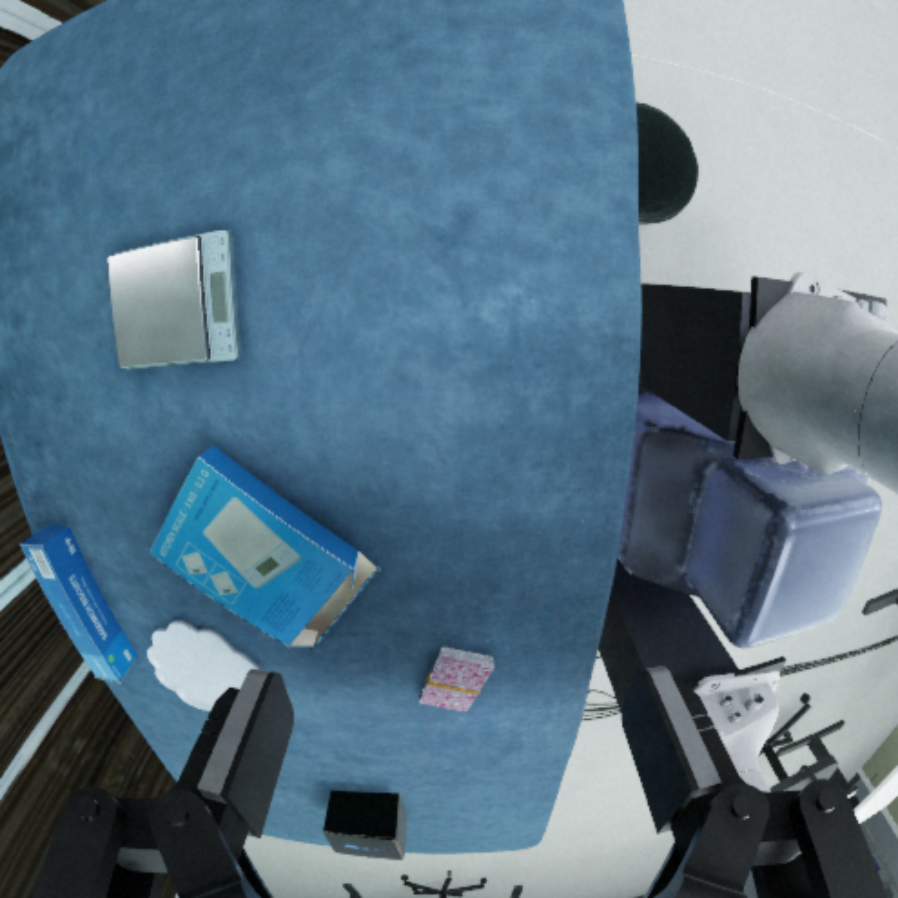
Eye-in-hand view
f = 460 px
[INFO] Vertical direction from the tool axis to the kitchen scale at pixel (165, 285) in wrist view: up
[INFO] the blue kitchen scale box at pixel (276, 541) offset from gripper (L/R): left by 15 cm
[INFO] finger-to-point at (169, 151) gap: 43 cm
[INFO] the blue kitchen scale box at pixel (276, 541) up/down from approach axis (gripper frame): down by 12 cm
